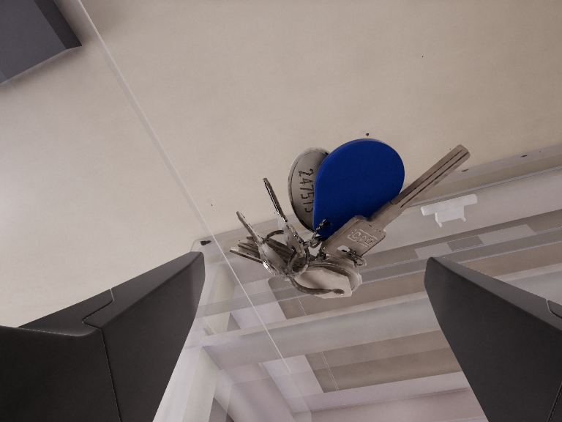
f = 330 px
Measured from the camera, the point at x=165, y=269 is 8.9 centimeters away.
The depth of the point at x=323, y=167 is 11.4 centimeters.
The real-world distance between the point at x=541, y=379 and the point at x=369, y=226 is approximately 6.7 centimeters.
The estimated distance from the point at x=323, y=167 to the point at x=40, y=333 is 8.9 centimeters.
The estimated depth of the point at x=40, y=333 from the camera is 4.6 centimeters.
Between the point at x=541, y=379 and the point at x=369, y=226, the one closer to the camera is the point at x=541, y=379.
